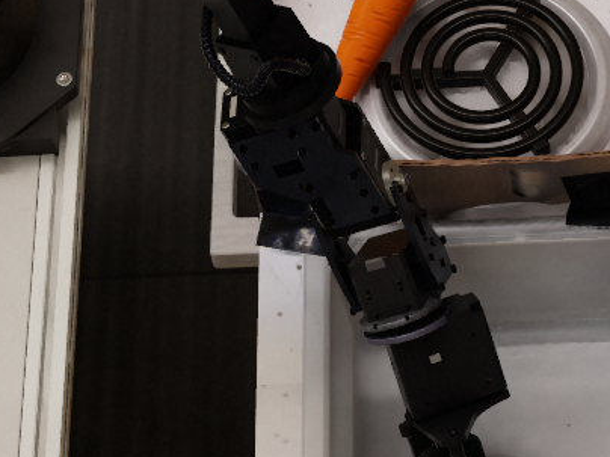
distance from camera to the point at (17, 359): 1.28 m.
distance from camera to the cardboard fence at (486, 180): 1.28 m.
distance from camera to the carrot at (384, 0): 1.32 m.
